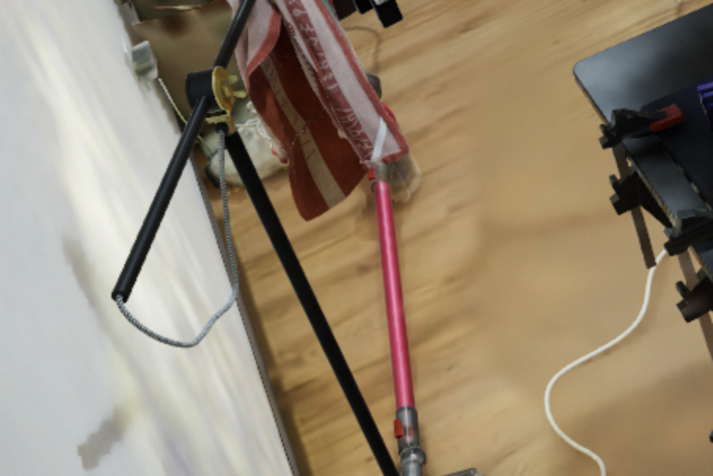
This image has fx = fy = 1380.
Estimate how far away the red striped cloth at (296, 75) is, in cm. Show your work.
True span ~ 14.4 cm
Edges: (249, 100), (352, 47)
Span in pixels = sqrt((352 - 249)**2 + (100 - 47)**2) = 116 px
Depth = focal length * true span / span in pixels = 1380 * 14.4 / 116 = 171.3 cm
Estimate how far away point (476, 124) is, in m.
3.29
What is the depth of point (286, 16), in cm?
157.4
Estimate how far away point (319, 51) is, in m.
1.61
